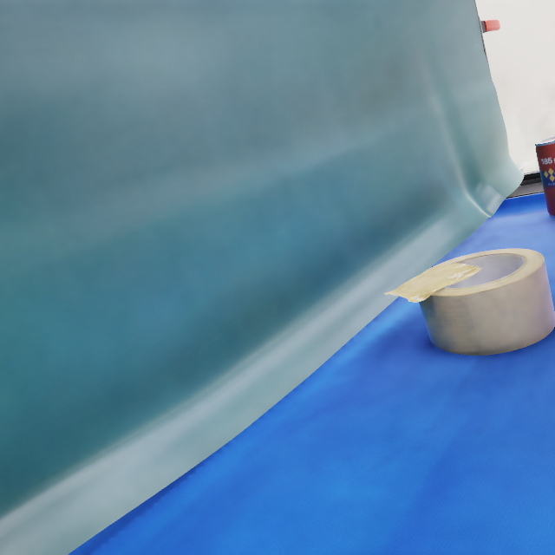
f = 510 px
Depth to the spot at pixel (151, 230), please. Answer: Maybe 417 mm.
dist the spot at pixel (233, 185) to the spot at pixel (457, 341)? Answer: Roughly 243 mm.
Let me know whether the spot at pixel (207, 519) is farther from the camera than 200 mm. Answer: yes
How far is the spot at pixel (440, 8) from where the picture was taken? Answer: Around 818 mm.
